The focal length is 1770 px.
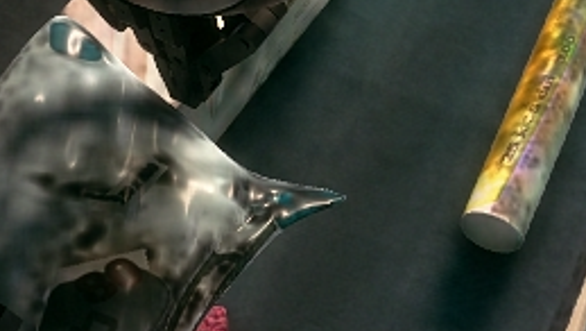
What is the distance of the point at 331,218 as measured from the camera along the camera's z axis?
1.024 metres

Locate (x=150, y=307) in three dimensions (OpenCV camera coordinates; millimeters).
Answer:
(-61, 61, 767)

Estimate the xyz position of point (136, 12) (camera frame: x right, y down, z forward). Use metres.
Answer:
(-0.069, -0.068, 0.788)

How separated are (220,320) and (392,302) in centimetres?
9.8

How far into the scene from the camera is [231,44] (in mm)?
760

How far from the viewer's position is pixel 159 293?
2.530 ft

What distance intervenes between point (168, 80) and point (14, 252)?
118 mm

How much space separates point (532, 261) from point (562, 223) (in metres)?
0.033

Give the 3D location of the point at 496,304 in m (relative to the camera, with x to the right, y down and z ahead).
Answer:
(0.116, 0.079, 1.003)

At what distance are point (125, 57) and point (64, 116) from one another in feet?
0.447

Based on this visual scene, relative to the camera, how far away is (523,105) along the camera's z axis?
1032 mm

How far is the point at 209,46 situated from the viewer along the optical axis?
2.609 ft

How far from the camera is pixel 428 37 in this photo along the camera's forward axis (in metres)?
1.093

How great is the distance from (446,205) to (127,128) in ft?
0.912

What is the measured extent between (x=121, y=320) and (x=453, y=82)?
382 mm

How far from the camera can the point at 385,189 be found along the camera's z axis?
3.399 feet

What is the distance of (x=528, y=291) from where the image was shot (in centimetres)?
100.9

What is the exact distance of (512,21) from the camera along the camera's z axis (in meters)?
1.104
